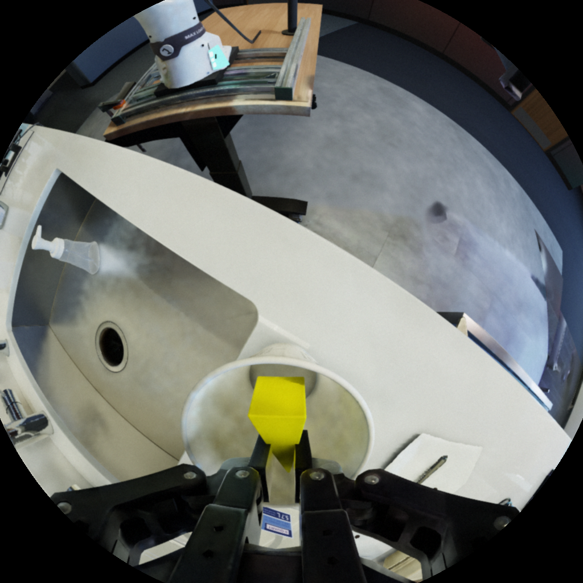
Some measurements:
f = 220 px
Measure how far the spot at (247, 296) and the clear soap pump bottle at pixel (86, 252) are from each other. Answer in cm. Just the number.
43.3
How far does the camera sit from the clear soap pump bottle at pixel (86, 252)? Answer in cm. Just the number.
32.1
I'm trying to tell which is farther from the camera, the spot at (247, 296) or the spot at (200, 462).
spot at (247, 296)
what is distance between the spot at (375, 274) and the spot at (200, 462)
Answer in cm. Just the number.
19.9
